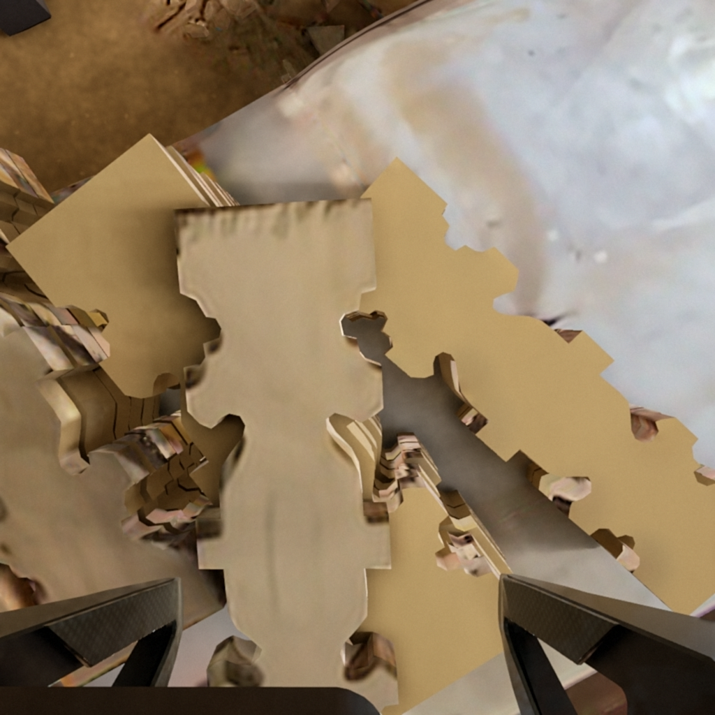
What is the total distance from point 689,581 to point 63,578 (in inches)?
9.92

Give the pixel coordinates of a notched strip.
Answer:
(242,265)

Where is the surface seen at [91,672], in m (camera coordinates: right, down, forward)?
(-0.099, 0.118, 0.188)

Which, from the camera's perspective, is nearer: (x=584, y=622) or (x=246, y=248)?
(x=584, y=622)

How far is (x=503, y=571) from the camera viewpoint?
0.227 metres

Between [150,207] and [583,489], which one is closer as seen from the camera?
[150,207]

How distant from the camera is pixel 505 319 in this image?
212mm

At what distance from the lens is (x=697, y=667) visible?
60mm

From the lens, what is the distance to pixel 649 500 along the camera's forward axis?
0.701ft

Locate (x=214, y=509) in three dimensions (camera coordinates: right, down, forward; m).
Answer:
(-0.051, 0.054, 0.177)

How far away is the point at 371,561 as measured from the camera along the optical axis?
0.558 feet

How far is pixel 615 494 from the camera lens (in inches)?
8.42

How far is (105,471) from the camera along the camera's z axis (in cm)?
18.3

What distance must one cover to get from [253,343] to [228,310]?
0.044 ft

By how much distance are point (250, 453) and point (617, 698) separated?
47.4cm

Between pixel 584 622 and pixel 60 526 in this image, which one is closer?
pixel 584 622

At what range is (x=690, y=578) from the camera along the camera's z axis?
0.705 ft

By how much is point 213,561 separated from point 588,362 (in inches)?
6.54
